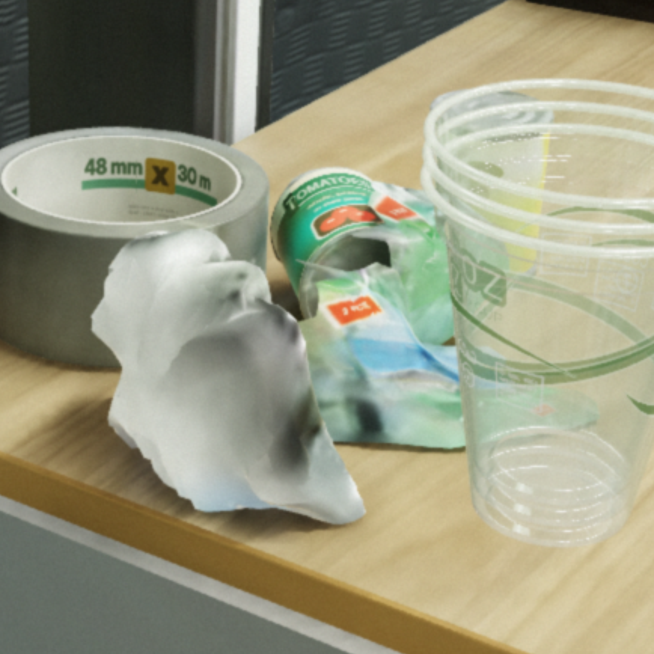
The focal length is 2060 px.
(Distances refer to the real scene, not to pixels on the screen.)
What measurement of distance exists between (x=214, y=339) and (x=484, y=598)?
0.354 ft

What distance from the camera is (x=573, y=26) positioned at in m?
1.071

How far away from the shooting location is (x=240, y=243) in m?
0.710

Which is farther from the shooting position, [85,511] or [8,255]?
[8,255]

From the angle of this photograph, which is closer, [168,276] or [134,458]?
[168,276]

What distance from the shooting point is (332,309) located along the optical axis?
0.682 metres

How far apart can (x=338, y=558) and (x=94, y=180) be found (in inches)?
8.82

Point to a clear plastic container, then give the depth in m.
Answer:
[623, 151], 0.626 m

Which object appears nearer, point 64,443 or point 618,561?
point 618,561

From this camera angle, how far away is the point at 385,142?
0.911 metres

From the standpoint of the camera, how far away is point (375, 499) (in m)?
0.640

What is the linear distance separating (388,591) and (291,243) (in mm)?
178

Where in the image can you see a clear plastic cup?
(479,207)

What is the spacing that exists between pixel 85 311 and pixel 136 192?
0.094 meters

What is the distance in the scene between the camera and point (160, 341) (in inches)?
23.62

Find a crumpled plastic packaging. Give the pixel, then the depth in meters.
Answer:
(186,356), 0.590 meters

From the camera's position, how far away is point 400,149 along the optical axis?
90.4 centimetres

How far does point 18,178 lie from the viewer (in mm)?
745

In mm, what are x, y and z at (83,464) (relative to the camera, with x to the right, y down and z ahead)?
(-77, 44, 649)

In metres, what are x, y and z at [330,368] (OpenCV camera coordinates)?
(0.001, 0.014, 0.681)
